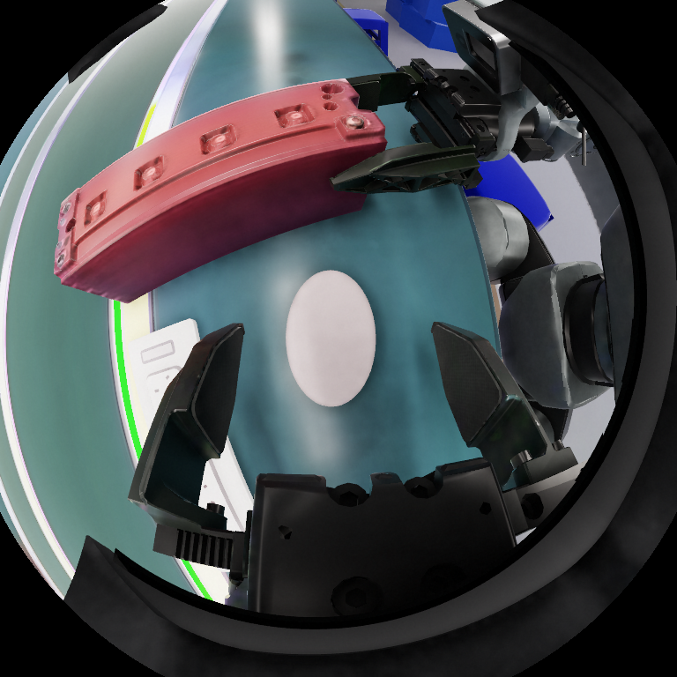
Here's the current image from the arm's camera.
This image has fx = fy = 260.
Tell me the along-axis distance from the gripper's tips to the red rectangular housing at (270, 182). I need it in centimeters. 3.3 cm.
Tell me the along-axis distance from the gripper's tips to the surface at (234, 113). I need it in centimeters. 4.8 cm.
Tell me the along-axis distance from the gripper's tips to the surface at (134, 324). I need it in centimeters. 3.3 cm.
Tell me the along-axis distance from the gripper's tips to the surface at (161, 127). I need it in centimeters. 16.4 cm.
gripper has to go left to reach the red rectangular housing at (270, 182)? Yes.
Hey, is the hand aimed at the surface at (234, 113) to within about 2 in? No.
